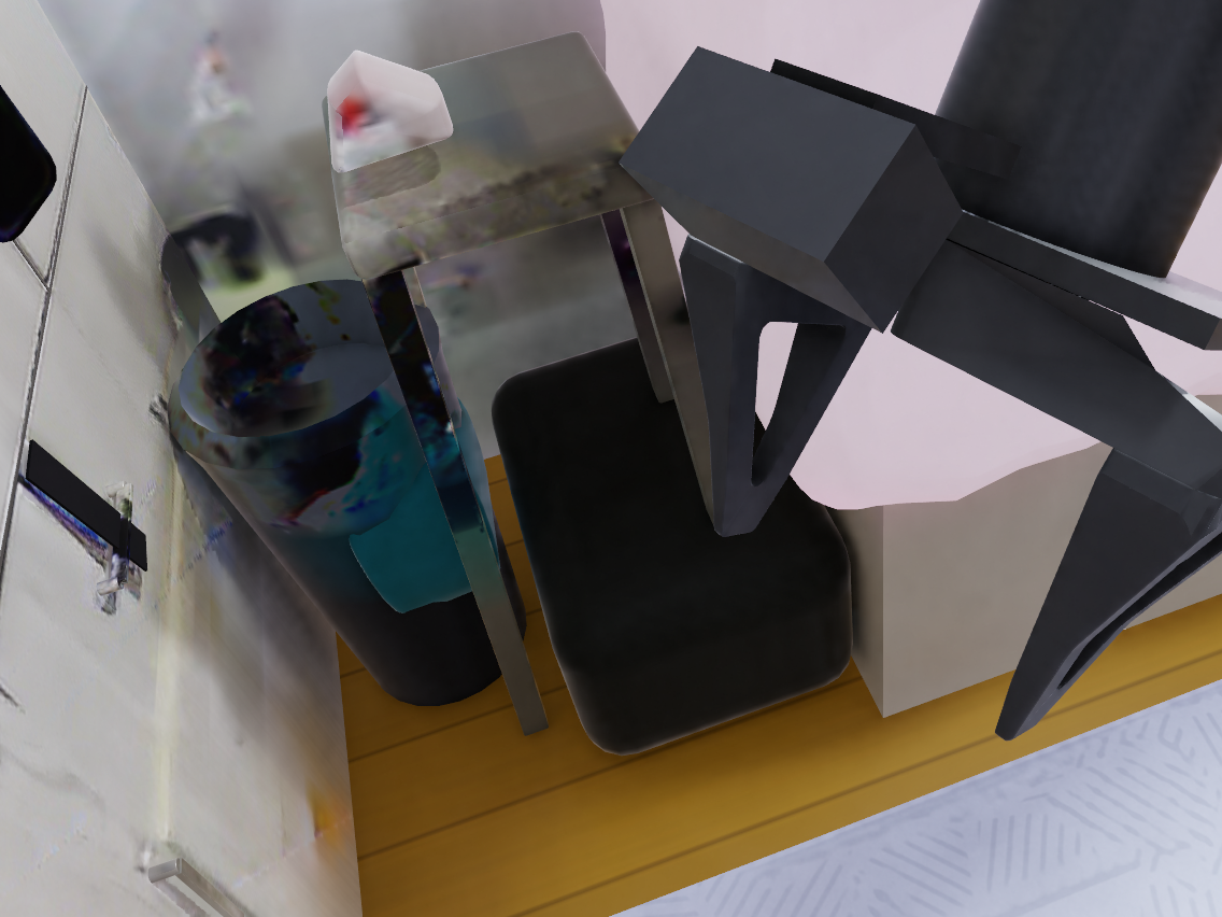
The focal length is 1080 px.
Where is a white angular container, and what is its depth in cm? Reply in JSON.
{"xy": [374, 124], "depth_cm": 76.3}
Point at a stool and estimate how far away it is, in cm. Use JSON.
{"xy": [519, 137], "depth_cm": 84.5}
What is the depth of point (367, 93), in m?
0.749
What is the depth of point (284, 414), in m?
1.078
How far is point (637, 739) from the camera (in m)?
1.152
